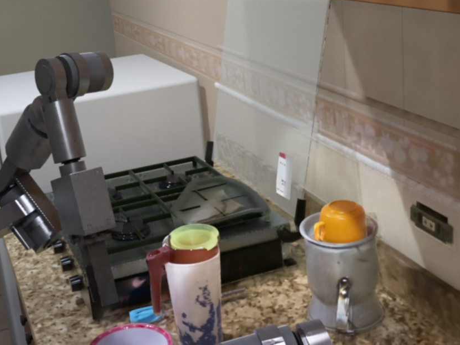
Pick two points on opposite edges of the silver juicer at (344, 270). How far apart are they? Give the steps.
Physical size ~ 12.5 cm
Endpoints: (306, 273), (379, 269)
Size in the image = sqrt((379 - 306)**2 + (273 - 269)**2) = 73 px
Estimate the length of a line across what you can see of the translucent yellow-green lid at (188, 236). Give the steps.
Physical size ~ 9.0 cm
Endpoints: (168, 236), (219, 237)
Size in the image = sqrt((219 - 168)**2 + (237 - 236)**2) = 51 px
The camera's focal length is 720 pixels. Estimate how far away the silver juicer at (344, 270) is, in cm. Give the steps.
Distance = focal length * physical size / size in the image = 720 * 12.5 / 73 = 123.3 cm
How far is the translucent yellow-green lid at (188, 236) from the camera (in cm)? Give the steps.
Distance = focal length * physical size / size in the image = 720 * 9.0 / 51 = 127.1 cm
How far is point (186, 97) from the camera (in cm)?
227.6
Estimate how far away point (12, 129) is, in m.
2.10
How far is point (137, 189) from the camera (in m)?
1.76
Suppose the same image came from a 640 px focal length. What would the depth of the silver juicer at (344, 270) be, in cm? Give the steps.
Distance = focal length * physical size / size in the image = 640 * 12.5 / 73 = 109.6 cm
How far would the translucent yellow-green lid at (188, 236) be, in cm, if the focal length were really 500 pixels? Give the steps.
Distance = focal length * physical size / size in the image = 500 * 9.0 / 51 = 88.2 cm
